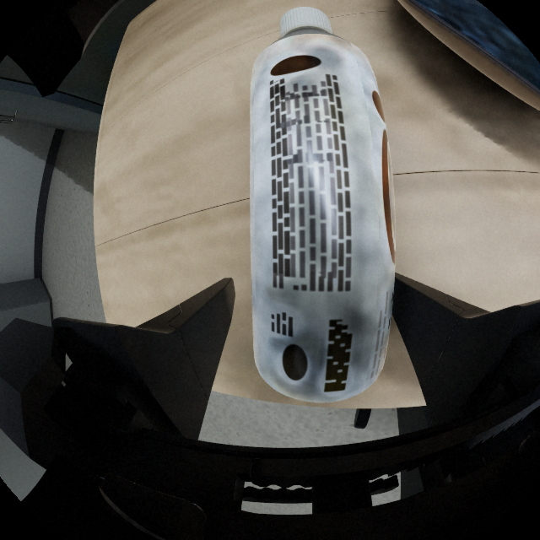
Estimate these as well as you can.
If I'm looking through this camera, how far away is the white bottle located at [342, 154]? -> ~2.7 inches
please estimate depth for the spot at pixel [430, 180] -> ~4.1 inches
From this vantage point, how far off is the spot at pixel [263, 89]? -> ~3.0 inches
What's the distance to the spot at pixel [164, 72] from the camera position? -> ~6.7 inches
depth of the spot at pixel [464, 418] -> ~1.4 inches
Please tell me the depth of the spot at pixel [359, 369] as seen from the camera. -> ~3.0 inches
